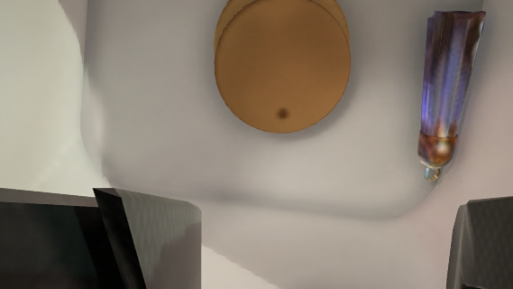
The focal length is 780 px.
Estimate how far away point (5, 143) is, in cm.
11.7
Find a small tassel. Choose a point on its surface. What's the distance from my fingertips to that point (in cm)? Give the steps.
Where the fingertips would meet: pixel (325, 276), depth ~ 9.3 cm
Small tassel: pixel (442, 87), depth ~ 15.2 cm
Ahead = object depth - fingertip depth = 15.2 - 9.3 = 5.9 cm
Right of the fingertips ~ 3.0 cm
Down from the fingertips ~ -3.5 cm
Total distance = sqrt(ahead**2 + right**2 + down**2) = sqrt(5.9**2 + 3.0**2 + (-3.5)**2) = 7.5 cm
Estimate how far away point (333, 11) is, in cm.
15.1
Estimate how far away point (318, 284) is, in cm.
14.1
